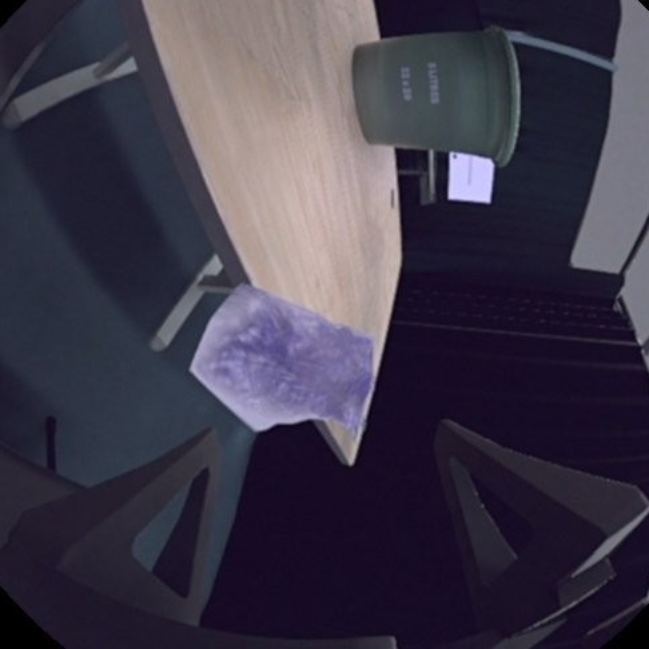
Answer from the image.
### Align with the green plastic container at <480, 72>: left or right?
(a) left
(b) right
b

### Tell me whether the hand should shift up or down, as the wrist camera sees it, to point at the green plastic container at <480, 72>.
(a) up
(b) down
a

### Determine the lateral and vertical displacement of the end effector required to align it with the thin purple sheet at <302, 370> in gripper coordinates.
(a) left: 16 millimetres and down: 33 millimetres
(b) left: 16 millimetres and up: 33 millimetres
a

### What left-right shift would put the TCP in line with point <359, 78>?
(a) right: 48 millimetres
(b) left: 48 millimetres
a

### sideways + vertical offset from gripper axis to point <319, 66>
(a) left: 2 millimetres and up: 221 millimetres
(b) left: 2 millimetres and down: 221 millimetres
a

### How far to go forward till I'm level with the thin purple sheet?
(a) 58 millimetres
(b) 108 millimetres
b

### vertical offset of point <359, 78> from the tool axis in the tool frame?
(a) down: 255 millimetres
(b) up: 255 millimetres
b

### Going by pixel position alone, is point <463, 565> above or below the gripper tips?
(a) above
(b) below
b

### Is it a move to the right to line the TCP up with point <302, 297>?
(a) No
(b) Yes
a

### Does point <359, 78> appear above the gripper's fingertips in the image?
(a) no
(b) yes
b

